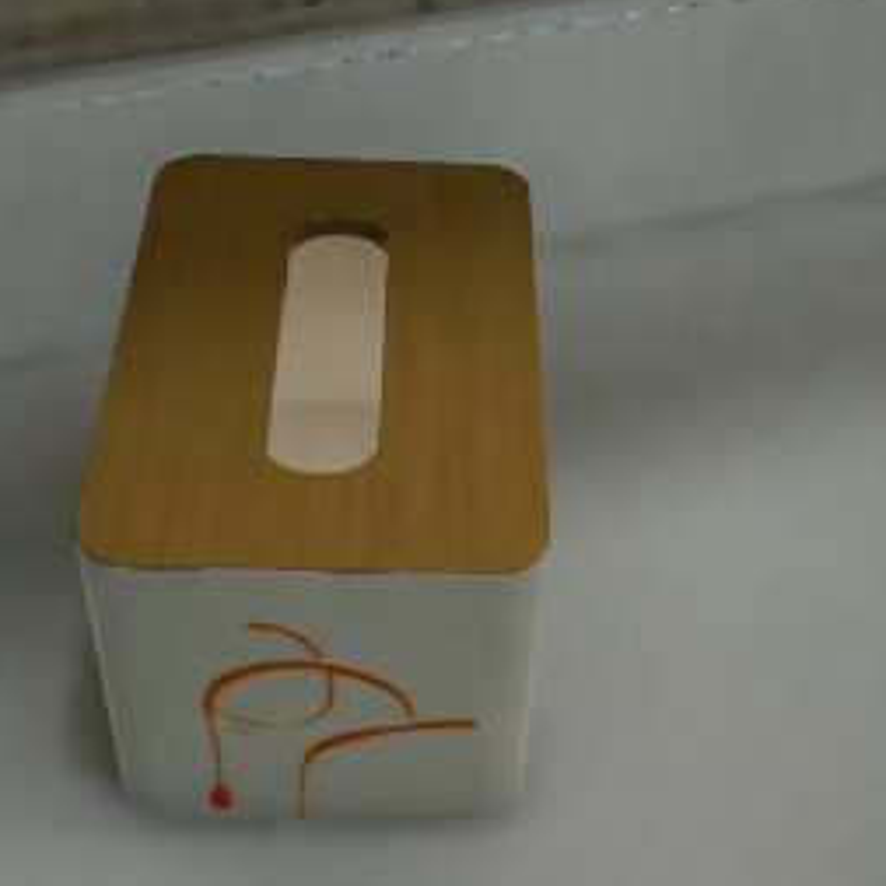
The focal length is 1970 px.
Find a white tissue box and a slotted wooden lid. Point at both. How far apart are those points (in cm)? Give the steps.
White tissue box: pixel (295, 698), depth ≈ 53.7 cm
Slotted wooden lid: pixel (481, 386), depth ≈ 56.9 cm
Gap in the image plane ≈ 10.3 cm
Depth gap = 56.9 − 53.7 = 3.2 cm
Straight-line distance = √(gap in the image plane² + depth gap²) = √(10.3² + 3.2²) = 10.8 cm
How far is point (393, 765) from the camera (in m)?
0.557
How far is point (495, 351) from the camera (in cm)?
58.4
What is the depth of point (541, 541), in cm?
51.7
